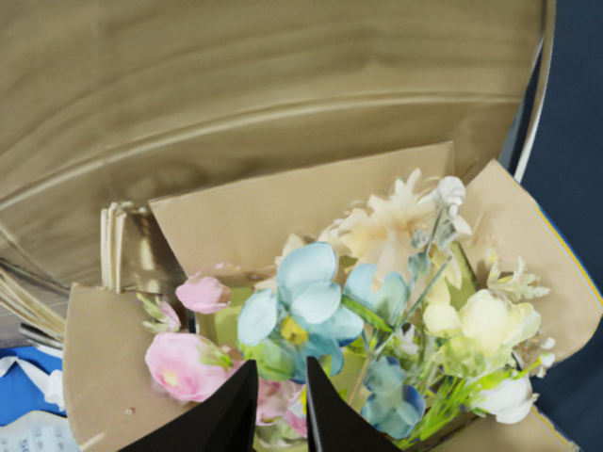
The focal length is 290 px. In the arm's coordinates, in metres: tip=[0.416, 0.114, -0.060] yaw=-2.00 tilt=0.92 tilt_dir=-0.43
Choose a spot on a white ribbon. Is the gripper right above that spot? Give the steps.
White ribbon: at (31, 369)
Where the gripper would land: (285, 379)
Offset right in the image ≈ -0.326 m
Offset up in the image ≈ -0.034 m (measured parallel to the ground, though from here the point appears above the landing spot)
Image right, in the arm's axes = (cos(yaw), sin(yaw)) = (cos(-2.00), sin(-2.00)) = (-0.416, -0.909)
Image up, in the arm's axes = (-sin(yaw), cos(yaw)) = (0.909, -0.416)
Move = offset right * image right + offset up * image up = -0.326 * (-0.416, -0.909) + (-0.034) * (0.909, -0.416) = (0.105, 0.310) m
Target = tip + move = (0.416, 0.114) + (0.105, 0.310) = (0.521, 0.424) m
Length of the move = sqrt(0.105^2 + 0.310^2) = 0.327 m
Lined up (within 0.02 m)? 0.327 >= 0.02, so no
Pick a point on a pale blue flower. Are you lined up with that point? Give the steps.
Pale blue flower: at (306, 313)
Where the gripper would land: (285, 379)
Offset right in the image ≈ 0.010 m
Offset up in the image ≈ 0.029 m
Image right, in the arm's axes = (cos(yaw), sin(yaw)) = (cos(-2.00), sin(-2.00)) = (-0.416, -0.909)
Image up, in the arm's axes = (-sin(yaw), cos(yaw)) = (0.909, -0.416)
Move = offset right * image right + offset up * image up = 0.010 * (-0.416, -0.909) + 0.029 * (0.909, -0.416) = (0.022, -0.021) m
Target = tip + move = (0.416, 0.114) + (0.022, -0.021) = (0.438, 0.093) m
Length of the move = sqrt(0.022^2 + (-0.021)^2) = 0.030 m
Lined up (within 0.02 m)? 0.030 >= 0.02, so no
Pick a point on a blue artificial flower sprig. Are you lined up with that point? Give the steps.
Blue artificial flower sprig: at (362, 278)
Where the gripper would land: (285, 379)
Offset right in the image ≈ 0.040 m
Offset up in the image ≈ 0.052 m
Image right, in the arm's axes = (cos(yaw), sin(yaw)) = (cos(-2.00), sin(-2.00)) = (-0.416, -0.909)
Image up, in the arm's axes = (-sin(yaw), cos(yaw)) = (0.909, -0.416)
Move = offset right * image right + offset up * image up = 0.040 * (-0.416, -0.909) + 0.052 * (0.909, -0.416) = (0.031, -0.058) m
Target = tip + move = (0.416, 0.114) + (0.031, -0.058) = (0.447, 0.056) m
Length of the move = sqrt(0.031^2 + (-0.058)^2) = 0.066 m
Lined up (within 0.02 m)? 0.066 >= 0.02, so no
